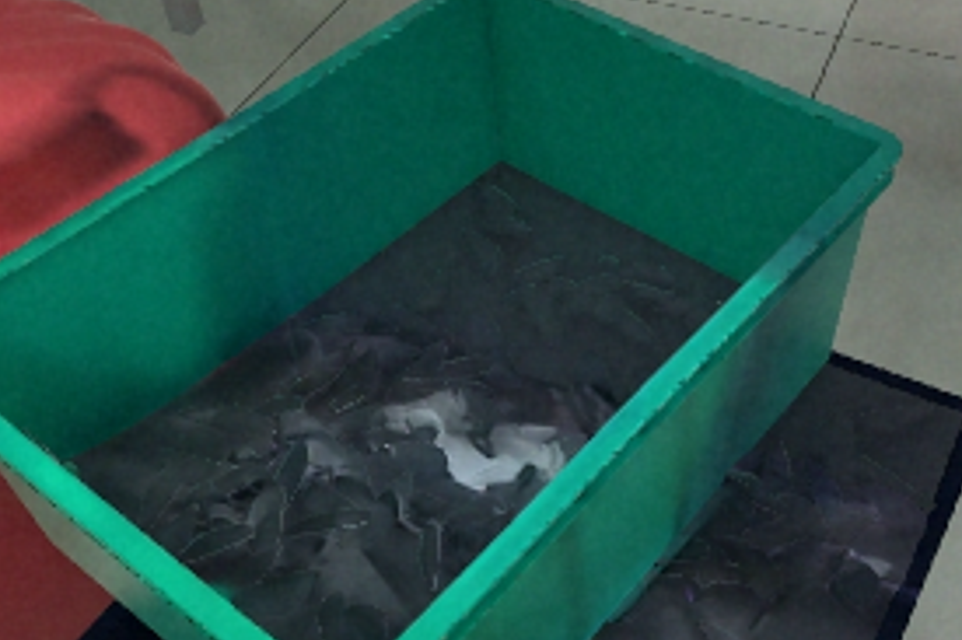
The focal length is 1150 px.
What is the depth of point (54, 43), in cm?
90.8
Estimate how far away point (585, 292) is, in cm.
97.6
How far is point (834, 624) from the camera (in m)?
0.839
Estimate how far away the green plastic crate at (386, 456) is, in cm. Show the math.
Physical span ≈ 57.2 cm
Opposite edges: (129, 611), (638, 24)
Span in the image = √((638 − 129)² + (611 − 24)²) = 777 px
Depth = focal length × physical span / span in the image = 1150 × 57.2 / 777 = 84.7 cm
